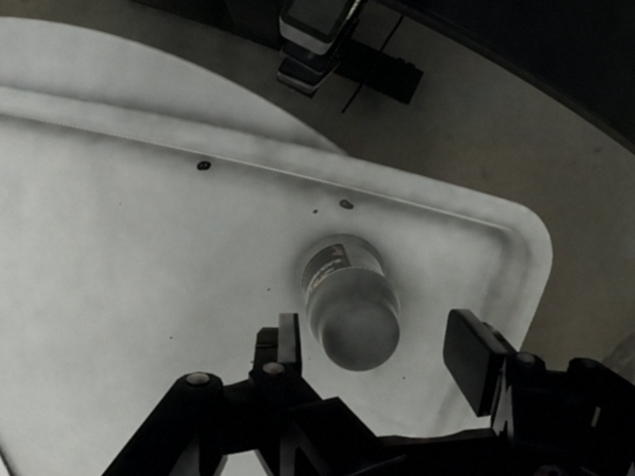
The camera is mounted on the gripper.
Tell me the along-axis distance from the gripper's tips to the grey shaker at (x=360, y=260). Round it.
Around 4 cm.
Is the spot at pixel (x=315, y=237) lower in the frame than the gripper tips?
No.
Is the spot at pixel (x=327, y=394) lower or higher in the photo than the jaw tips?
Lower.
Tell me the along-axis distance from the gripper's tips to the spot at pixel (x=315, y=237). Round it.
Around 7 cm.
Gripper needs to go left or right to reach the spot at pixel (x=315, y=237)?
Left.
